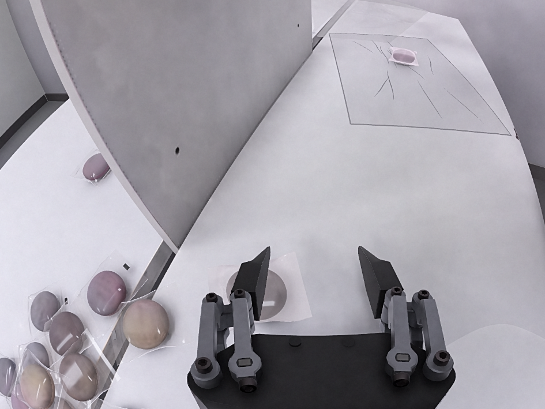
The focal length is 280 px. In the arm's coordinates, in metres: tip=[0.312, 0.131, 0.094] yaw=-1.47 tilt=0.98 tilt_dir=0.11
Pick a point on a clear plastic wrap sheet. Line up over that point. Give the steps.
Clear plastic wrap sheet: pixel (399, 102)
Spot straight below the gripper: (313, 279)
Gap right in the image ≈ 0.139 m
Gap up in the image ≈ 0.270 m
Image right, in the arm's axes = (cos(yaw), sin(yaw)) = (cos(-1.47), sin(-1.47)) = (0.101, -0.995)
Image up, in the arm's axes = (-sin(yaw), cos(yaw)) = (0.995, 0.101)
Move = gap right × image right + gap up × image up = 0.139 × (0.101, -0.995) + 0.270 × (0.995, 0.101) = (0.283, -0.111) m
Target = tip + move = (0.312, 0.131) + (0.283, -0.111) = (0.595, 0.020) m
Length of the move = √(0.283² + (-0.111)²) = 0.304 m
Lined up already (within 0.02 m)? 0.304 ≥ 0.02, so no
